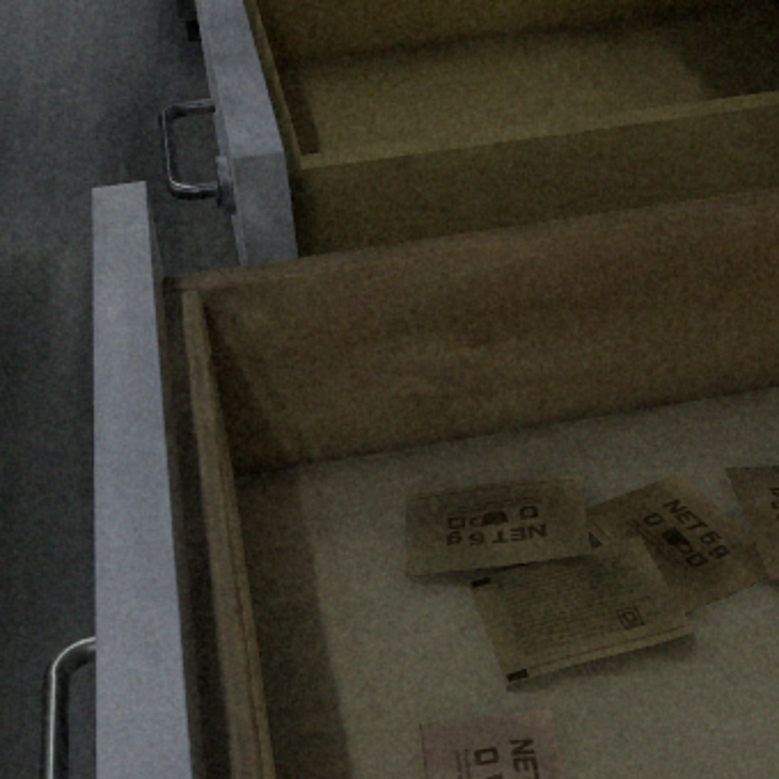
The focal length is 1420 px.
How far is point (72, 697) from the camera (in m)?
1.442
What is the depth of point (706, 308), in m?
0.527
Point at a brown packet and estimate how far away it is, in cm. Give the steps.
Pixel: (541, 525)
Edges: (405, 535), (586, 513)
Apparent size = sqrt((586 - 405)**2 + (535 - 513)**2) = 182 px
Actual size ~ 6.3 cm
Depth = focal length * actual size / apparent size = 1420 * 6.3 / 182 = 49.2 cm
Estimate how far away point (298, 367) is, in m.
0.505
